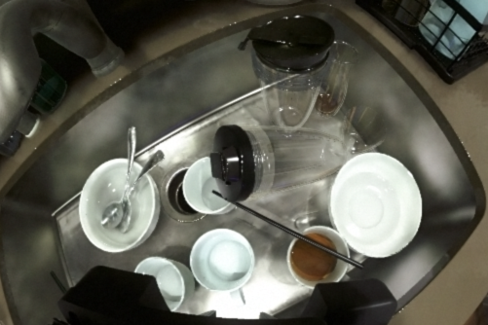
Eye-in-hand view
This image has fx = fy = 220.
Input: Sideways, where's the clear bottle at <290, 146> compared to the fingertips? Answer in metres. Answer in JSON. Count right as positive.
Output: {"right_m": 0.058}
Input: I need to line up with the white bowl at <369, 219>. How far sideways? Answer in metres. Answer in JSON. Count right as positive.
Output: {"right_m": 0.210}
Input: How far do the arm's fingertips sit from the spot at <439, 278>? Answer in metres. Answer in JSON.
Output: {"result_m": 0.204}
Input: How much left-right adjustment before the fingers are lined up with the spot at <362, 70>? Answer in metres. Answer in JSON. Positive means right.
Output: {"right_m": 0.200}
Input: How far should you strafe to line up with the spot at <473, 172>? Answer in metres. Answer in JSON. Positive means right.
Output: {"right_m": 0.300}
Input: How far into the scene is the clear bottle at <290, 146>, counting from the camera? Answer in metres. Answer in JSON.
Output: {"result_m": 0.259}
